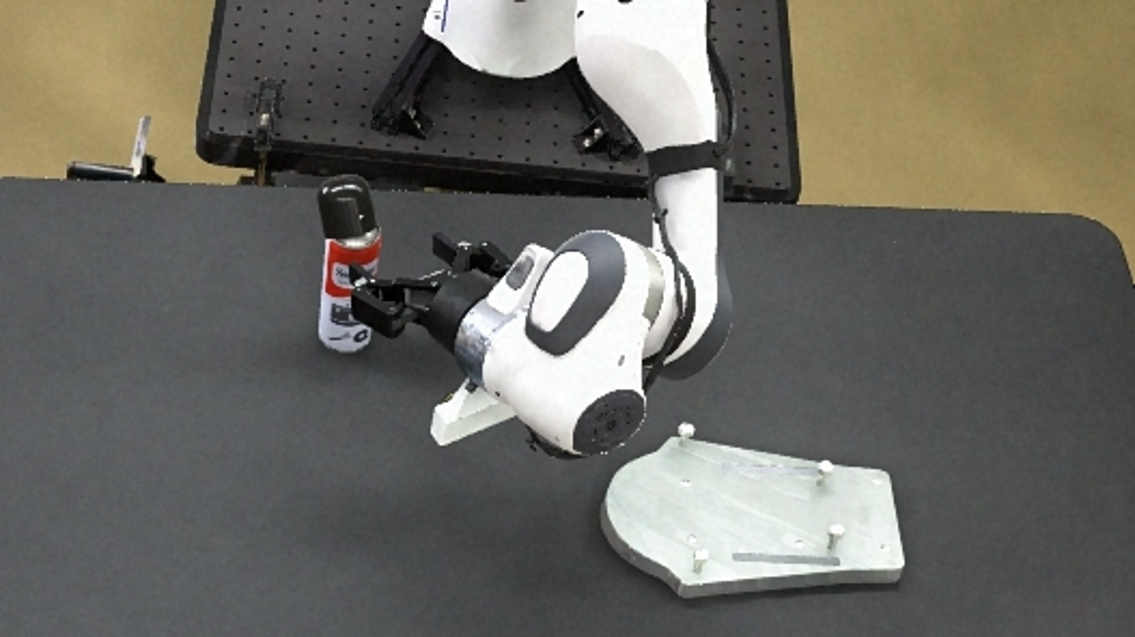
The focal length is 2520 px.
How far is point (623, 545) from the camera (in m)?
2.352
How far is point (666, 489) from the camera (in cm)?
239.2
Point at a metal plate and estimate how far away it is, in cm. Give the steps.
Position in the image: (744, 528)
Endpoints: (601, 517), (893, 495)
Span in pixels = √((893 − 601)² + (517 − 495)²) = 293 px
Physical span ≈ 28.6 cm
Distance = focal length × physical span ÷ span in pixels = 2520 × 28.6 ÷ 293 = 246.0 cm
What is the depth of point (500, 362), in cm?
215.5
